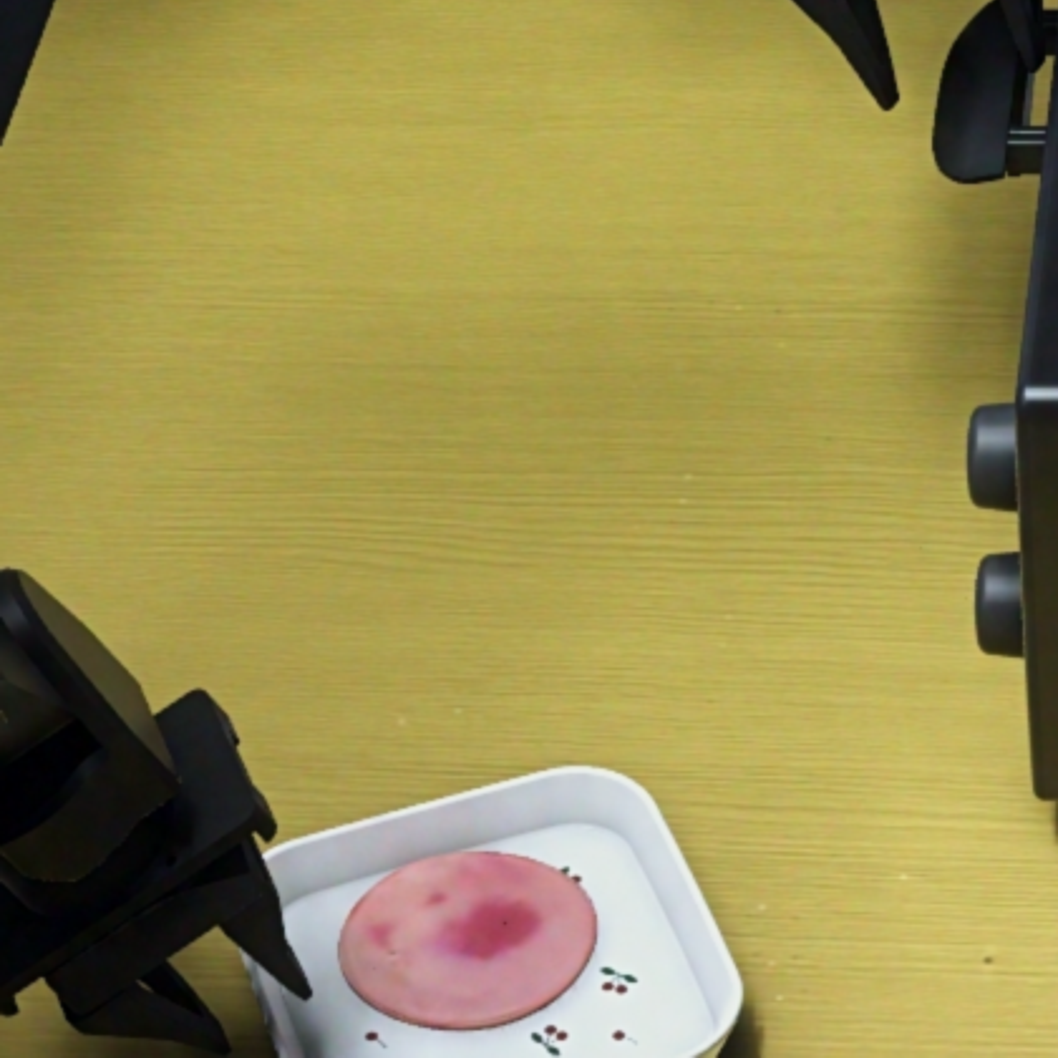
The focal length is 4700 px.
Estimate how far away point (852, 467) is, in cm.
175.2
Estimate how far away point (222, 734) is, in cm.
144.5
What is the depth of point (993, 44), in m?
1.65
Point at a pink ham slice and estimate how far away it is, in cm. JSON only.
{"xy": [449, 948], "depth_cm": 155.2}
